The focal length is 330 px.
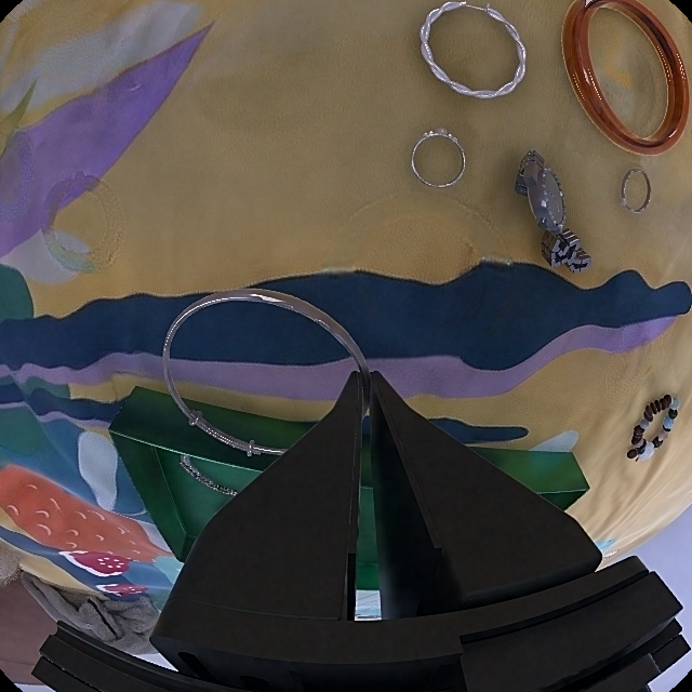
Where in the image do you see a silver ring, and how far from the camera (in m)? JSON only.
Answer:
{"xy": [438, 131], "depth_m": 0.089}

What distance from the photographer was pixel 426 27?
0.220 ft

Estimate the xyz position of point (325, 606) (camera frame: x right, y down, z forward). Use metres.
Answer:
(-0.002, 0.026, 0.025)

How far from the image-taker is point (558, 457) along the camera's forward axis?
18.6 cm

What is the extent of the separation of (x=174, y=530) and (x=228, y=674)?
11.39 inches

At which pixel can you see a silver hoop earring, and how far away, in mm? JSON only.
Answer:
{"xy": [519, 70], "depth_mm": 73}

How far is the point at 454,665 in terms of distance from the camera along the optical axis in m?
0.020

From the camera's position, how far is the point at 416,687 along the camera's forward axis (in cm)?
2.5

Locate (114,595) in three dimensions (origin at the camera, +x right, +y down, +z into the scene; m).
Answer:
(-0.464, 0.499, 0.398)

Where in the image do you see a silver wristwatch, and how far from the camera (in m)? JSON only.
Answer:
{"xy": [551, 202], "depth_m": 0.085}

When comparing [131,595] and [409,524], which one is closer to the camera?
[409,524]

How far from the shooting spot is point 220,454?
0.139m

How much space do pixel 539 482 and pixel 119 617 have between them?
2.569 ft

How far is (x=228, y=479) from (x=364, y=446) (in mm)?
104

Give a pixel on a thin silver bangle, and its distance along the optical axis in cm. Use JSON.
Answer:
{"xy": [242, 295], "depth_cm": 8.1}

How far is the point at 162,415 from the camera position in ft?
0.479

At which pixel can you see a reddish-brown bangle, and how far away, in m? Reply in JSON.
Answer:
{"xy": [633, 144], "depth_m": 0.073}

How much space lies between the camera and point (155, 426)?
0.139m

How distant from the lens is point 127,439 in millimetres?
147

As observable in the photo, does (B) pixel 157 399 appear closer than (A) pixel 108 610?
Yes

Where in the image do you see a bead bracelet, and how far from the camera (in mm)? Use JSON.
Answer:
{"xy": [647, 447], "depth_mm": 191}

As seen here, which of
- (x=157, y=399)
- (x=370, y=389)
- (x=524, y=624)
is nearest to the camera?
(x=524, y=624)
